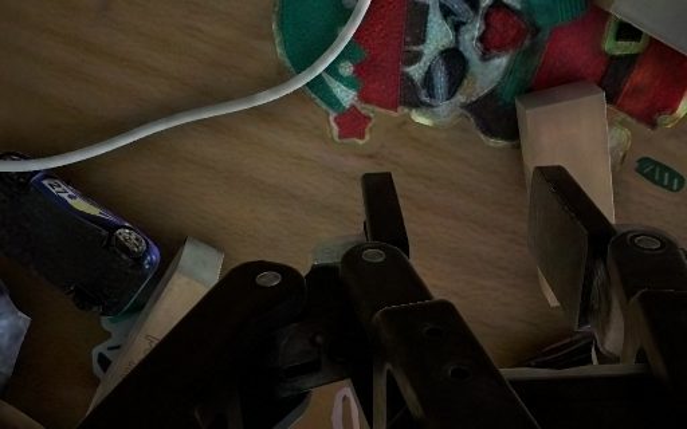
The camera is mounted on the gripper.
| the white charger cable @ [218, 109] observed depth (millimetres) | 232 |
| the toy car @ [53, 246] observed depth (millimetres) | 232 |
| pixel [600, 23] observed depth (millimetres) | 229 |
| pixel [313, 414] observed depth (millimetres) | 296 |
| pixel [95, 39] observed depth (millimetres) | 226 |
